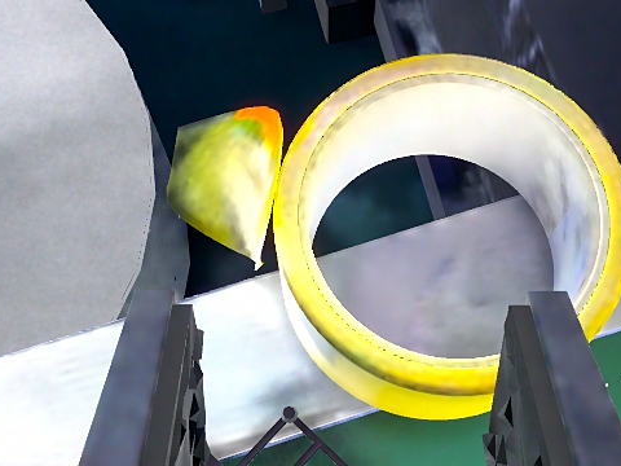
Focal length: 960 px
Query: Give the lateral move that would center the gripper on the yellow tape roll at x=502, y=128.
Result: Right: 5.0 cm
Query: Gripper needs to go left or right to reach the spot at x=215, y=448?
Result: Left
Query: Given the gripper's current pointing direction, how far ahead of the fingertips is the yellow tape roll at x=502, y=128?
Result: 16.6 cm
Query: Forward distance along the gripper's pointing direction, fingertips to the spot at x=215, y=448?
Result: 11.5 cm
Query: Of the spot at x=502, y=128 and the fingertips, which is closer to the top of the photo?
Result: The spot at x=502, y=128
